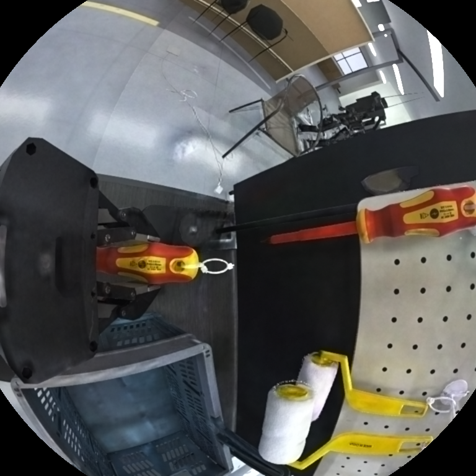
By how much should the gripper move forward to bring its tips level with the blue grey basket near (121, 381)?
6.9 centimetres
Is the blue grey basket near (121, 381) to your left, gripper-wise? Reply YES or NO.
YES
In the gripper's frame of reference, is the blue grey basket near (121, 381) up or down from the jaws' axis, and how much?
Down by 20.0 centimetres
